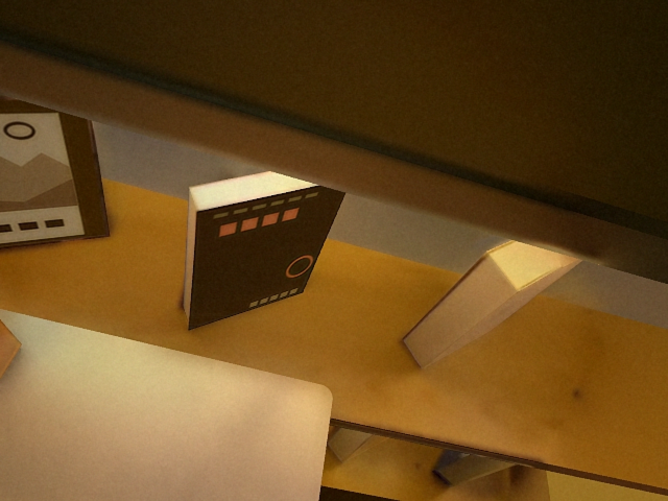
How far off is point 18,405 from whoever took this picture? -> ~36.8 cm
How far off is the dark brown book located at 230,245 from whoever took this picture? -> ~45.8 cm
How far off is the cream book located at 513,267 from whoever took this picture? -> ~45.1 cm
How far off is point 164,469 from whoever took this picture? -> ~37.1 cm
How far off is point 8,110 from whoever took this picture? -> ~42.3 cm
How far off is point 499,283 from whoever took this picture? -> ~45.2 cm
